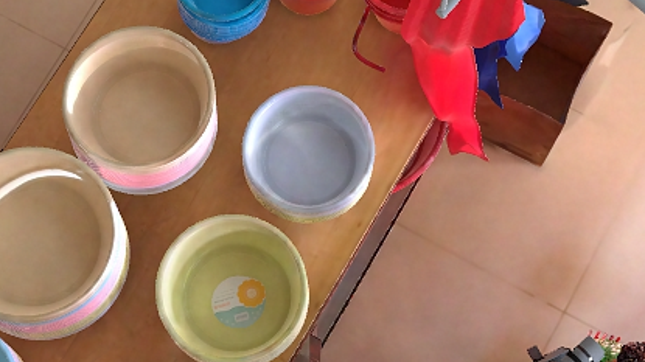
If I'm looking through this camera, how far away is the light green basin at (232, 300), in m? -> 3.44 meters
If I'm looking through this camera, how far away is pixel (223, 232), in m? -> 3.42 meters
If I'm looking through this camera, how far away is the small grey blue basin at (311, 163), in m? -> 3.54 meters
